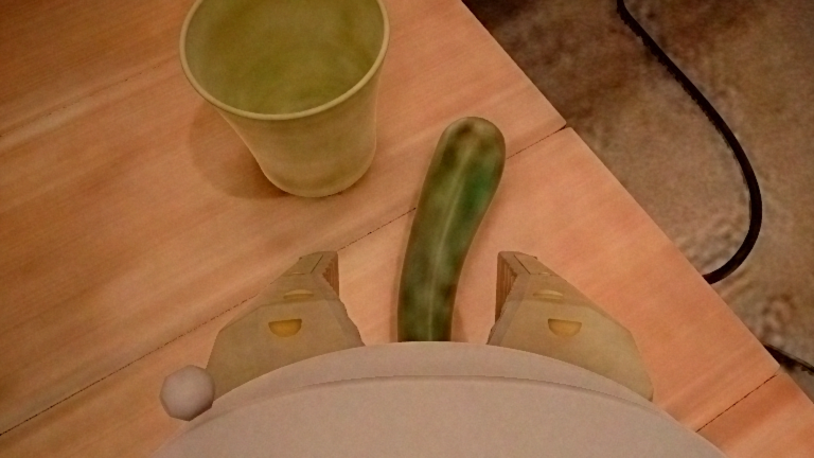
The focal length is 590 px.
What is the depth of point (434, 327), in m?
0.236
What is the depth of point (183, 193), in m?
0.290
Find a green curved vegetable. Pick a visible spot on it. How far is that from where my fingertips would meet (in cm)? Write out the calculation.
Where the fingertips would meet: at (417, 287), depth ≈ 20.6 cm
Green curved vegetable: at (467, 192), depth ≈ 25.3 cm
Ahead = object depth − fingertip depth = 25.3 − 20.6 = 4.7 cm
Right of the fingertips ≈ 2.3 cm
Down from the fingertips ≈ -3.6 cm
Total distance = √(ahead² + right² + down²) = √(4.7² + 2.3² + (-3.6)²) = 6.4 cm
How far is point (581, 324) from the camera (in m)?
0.120
